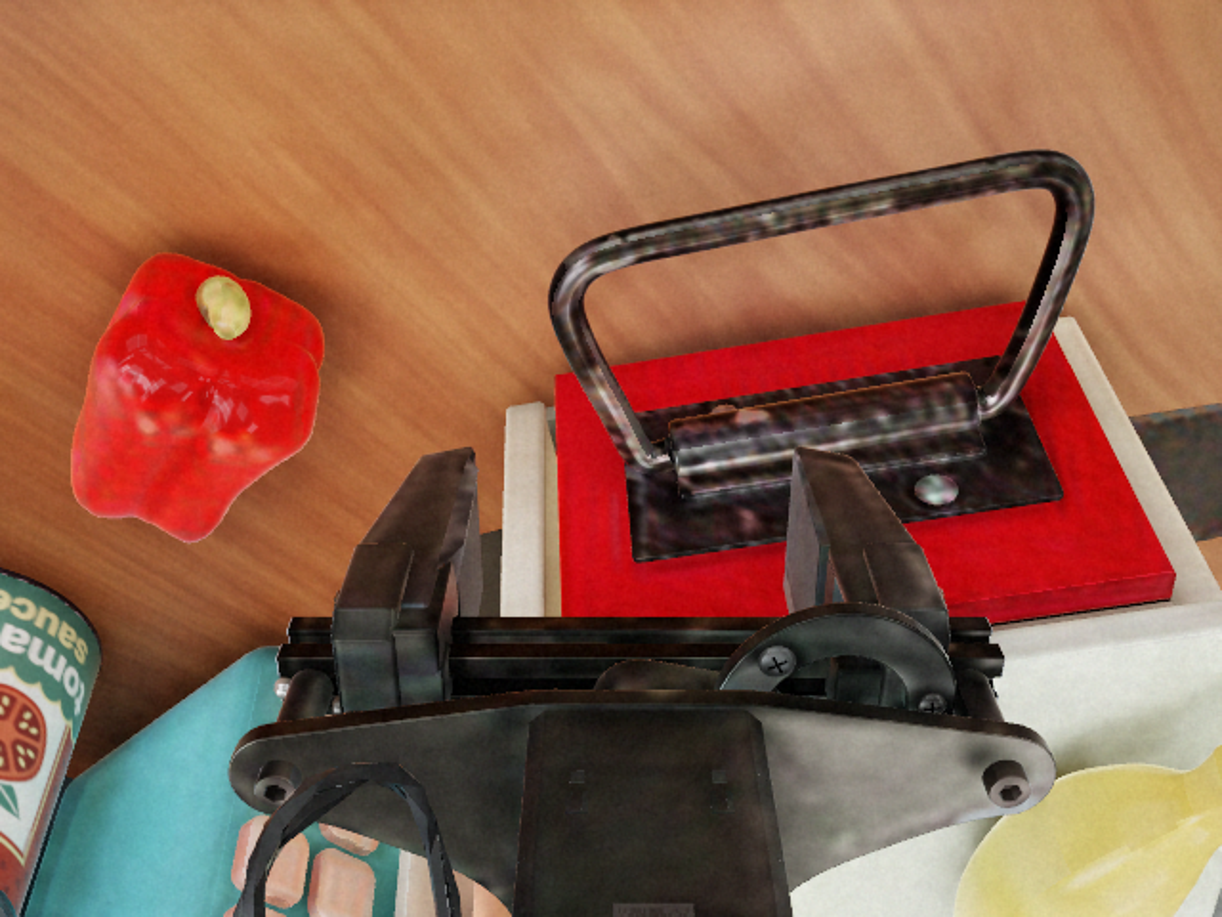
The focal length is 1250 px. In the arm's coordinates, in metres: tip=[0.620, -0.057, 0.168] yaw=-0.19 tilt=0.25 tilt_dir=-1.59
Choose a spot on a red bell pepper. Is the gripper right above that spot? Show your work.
Red bell pepper: pixel (218, 365)
Where the gripper would land: (614, 239)
Offset right in the picture ≈ -0.081 m
Offset up in the picture ≈ -0.005 m
Picture right, in the arm's axes = (cos(yaw), sin(yaw)) = (cos(-0.19), sin(-0.19)) = (0.982, -0.189)
Picture up, in the arm's axes = (-sin(yaw), cos(yaw)) = (0.189, 0.982)
Move = offset right × picture right + offset up × picture up = -0.081 × (0.982, -0.189) + (-0.005) × (0.189, 0.982) = (-0.080, 0.010) m
New position = tip + move = (0.620, -0.057) + (-0.080, 0.010) = (0.540, -0.047) m
Distance to move = √((-0.080)² + 0.010²) = 0.081 m
Lined up (within 0.02 m)? 0.081 ≥ 0.02, so no
